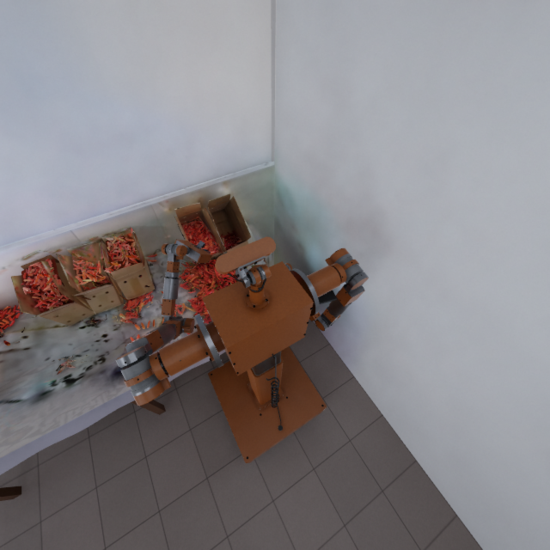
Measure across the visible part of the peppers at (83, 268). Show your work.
Real span ≈ 13.0 cm
Edge pixels: (75, 271), (100, 264)
Span in the image = √((100 − 75)² + (271 − 264)²) = 26 px
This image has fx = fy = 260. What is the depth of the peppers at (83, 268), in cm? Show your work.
Distance from the camera = focal length × real span ÷ span in the image = 260 × 13.0 ÷ 26 = 130.0 cm
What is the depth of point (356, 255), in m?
1.311
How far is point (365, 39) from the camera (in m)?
0.813
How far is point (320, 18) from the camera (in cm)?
92.5
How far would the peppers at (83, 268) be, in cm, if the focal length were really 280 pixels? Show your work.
Distance from the camera = focal length × real span ÷ span in the image = 280 × 13.0 ÷ 26 = 140.0 cm
